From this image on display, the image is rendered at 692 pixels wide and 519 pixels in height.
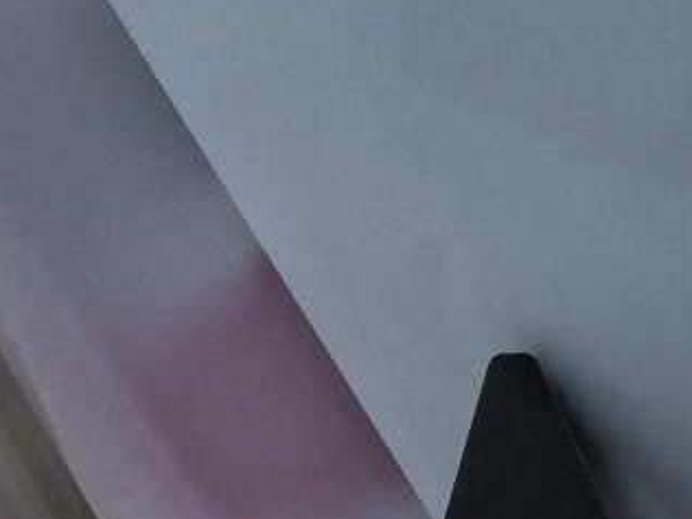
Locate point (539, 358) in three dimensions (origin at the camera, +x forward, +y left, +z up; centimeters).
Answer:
(10.0, -2.1, -1.1)

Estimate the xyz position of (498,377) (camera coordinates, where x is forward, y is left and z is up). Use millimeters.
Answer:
(96, -16, -12)

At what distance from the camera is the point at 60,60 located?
340 mm

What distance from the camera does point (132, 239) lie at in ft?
0.920

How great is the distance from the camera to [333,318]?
0.660 feet

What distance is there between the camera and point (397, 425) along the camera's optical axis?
189 millimetres

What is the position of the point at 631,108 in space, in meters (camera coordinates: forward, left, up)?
(0.062, -0.020, 0.011)

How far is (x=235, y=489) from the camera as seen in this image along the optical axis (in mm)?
227

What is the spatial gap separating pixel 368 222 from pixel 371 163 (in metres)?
0.016

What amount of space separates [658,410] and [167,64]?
0.213m

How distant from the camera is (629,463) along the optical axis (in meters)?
0.090

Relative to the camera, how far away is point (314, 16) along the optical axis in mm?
120

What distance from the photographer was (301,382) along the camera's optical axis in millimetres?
241

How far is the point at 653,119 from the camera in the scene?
0.197ft
